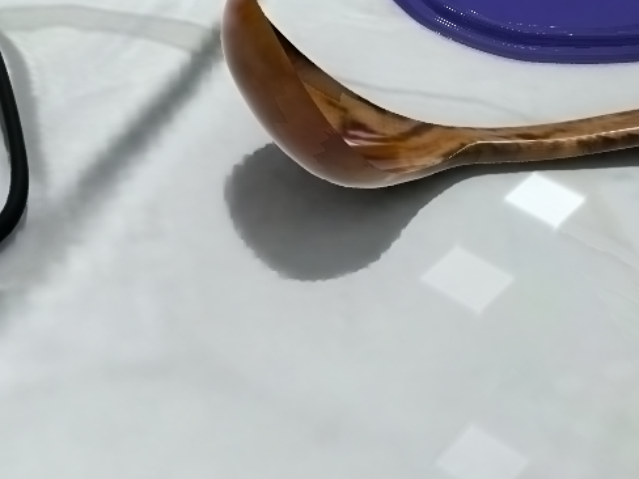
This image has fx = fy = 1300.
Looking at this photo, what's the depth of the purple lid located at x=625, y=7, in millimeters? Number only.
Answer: 605
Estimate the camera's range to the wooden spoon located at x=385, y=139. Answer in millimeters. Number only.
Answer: 482
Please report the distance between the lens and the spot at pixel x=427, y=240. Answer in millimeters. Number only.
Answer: 449
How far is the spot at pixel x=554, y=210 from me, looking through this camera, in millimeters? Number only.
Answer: 476
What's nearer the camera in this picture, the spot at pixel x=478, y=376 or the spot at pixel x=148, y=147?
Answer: spot at pixel x=478, y=376
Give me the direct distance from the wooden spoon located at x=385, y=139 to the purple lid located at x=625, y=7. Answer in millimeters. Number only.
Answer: 184
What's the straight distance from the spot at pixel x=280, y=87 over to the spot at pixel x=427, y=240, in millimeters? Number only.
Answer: 80
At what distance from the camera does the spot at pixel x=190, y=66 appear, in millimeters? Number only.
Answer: 511
